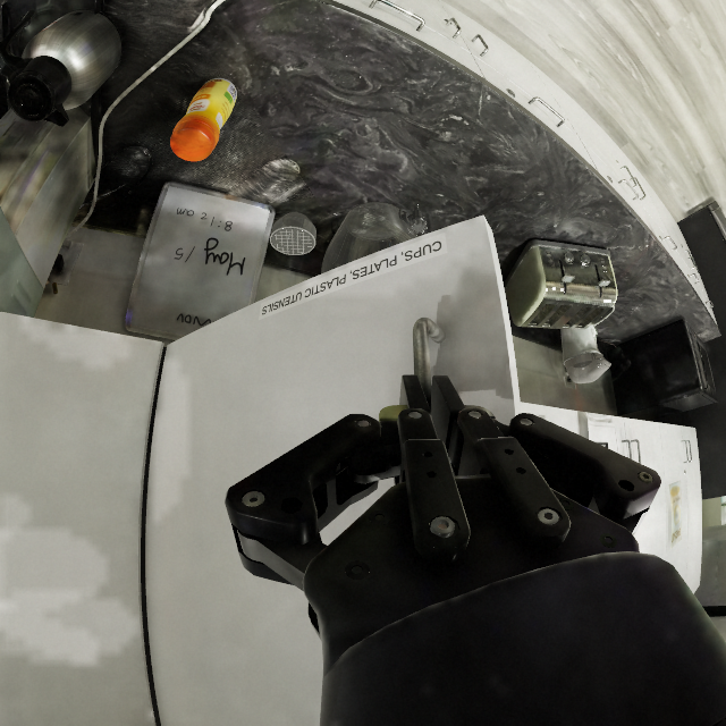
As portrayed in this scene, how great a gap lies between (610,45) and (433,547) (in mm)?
1753

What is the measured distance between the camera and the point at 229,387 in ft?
1.015

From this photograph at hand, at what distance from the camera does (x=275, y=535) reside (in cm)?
7.9

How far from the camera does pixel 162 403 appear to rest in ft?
1.260

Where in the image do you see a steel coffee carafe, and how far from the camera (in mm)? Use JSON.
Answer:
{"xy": [66, 73], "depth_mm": 281}

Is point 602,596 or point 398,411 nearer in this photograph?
point 602,596

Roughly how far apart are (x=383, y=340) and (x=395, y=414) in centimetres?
9.7

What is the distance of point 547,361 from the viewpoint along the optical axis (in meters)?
1.315

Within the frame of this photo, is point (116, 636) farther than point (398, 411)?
Yes

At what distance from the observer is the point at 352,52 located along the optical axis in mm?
444

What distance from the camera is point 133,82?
0.435 m

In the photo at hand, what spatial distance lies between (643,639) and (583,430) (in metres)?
0.929

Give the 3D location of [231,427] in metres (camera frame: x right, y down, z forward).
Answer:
(-0.110, 0.054, 0.292)

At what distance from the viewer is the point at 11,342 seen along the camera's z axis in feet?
1.010

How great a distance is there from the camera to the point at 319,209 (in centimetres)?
82.3

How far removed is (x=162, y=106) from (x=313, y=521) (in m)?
0.766

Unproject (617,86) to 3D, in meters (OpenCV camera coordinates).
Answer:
(1.083, -1.174, 0.973)

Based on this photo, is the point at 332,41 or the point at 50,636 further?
the point at 332,41

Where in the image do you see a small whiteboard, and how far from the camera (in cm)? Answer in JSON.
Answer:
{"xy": [216, 261], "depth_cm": 75.0}
